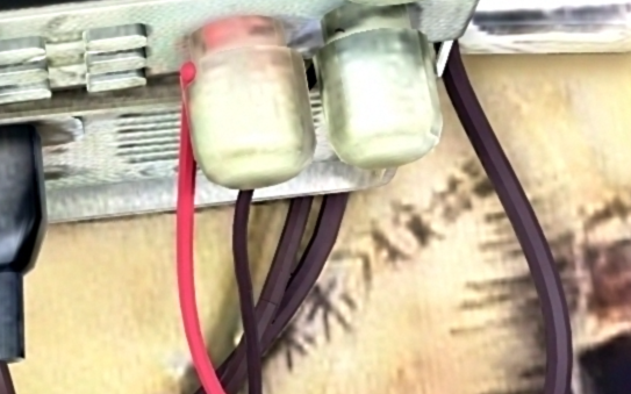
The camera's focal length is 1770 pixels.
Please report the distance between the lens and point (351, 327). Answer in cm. about 51.7 centimeters
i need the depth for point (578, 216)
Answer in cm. about 53.4 centimeters
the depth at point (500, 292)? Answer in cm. about 52.5 centimeters
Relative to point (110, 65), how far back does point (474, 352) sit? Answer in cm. about 14.4 centimeters
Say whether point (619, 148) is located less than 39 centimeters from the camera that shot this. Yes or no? no
